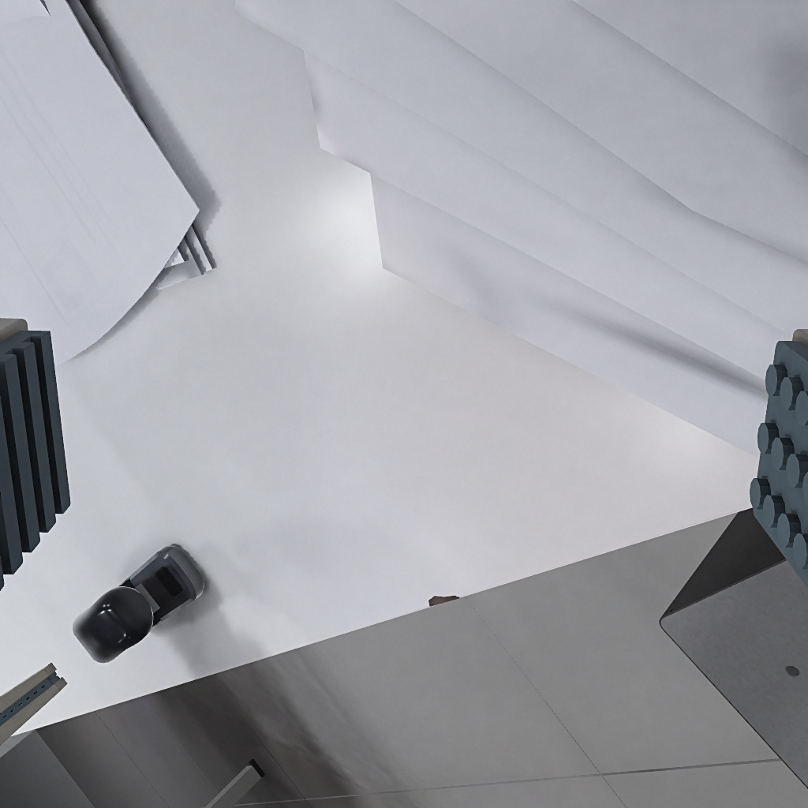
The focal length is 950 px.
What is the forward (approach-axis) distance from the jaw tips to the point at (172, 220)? Around 22.2cm forward.
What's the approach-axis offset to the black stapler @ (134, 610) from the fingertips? 29.2cm in the pointing direction.
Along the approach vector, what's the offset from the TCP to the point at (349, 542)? About 23.0cm, forward only.
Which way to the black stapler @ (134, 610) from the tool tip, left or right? Left, I think.
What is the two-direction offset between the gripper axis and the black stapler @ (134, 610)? Move the gripper 13.6cm left and 20.9cm down.
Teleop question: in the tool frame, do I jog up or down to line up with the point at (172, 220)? Move the gripper down.
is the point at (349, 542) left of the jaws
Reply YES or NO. YES
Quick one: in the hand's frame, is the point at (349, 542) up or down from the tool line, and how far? Move the gripper 13.9cm down.
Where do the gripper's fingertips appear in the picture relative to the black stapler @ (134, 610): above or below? The gripper's fingertips appear above the black stapler @ (134, 610) in the picture.
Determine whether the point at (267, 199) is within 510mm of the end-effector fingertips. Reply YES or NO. YES
